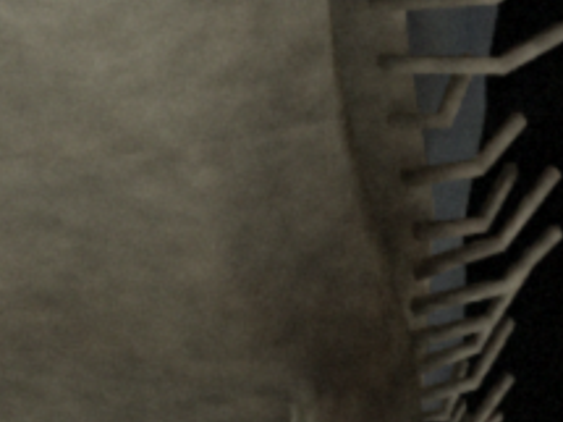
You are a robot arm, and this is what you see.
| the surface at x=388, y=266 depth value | 4.0 in. |
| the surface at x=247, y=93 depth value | 3.0 in. |
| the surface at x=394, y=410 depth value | 3.8 in. |
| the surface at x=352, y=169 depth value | 3.5 in. |
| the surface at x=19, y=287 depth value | 3.5 in. |
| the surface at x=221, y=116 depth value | 3.1 in. |
